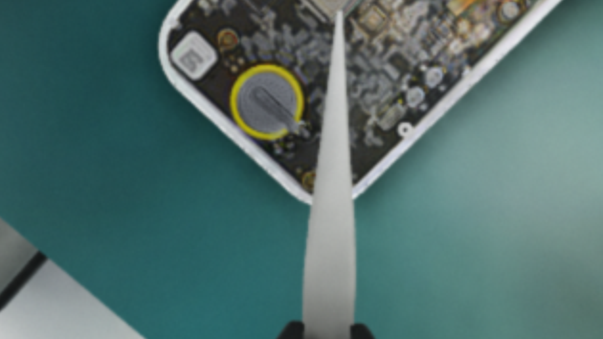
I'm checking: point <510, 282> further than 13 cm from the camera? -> yes
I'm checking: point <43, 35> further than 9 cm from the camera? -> yes
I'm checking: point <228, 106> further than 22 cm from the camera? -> no
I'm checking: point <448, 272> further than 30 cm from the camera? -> no
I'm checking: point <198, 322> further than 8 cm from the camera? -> yes
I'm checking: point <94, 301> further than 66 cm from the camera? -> yes
